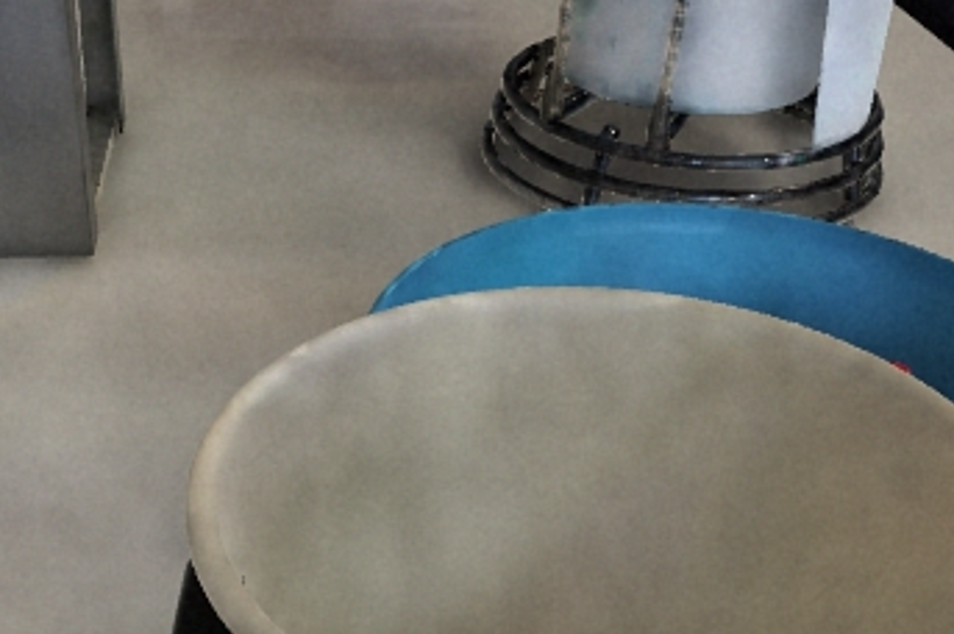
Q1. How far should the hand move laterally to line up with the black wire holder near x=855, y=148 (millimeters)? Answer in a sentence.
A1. In the left-right direction, the black wire holder near x=855, y=148 is displaced from the claw by 184 millimeters to the right.

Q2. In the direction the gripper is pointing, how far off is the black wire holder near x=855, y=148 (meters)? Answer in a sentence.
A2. Only counting the approach direction, the black wire holder near x=855, y=148 is forward of the fingertip plane by 0.358 meters.

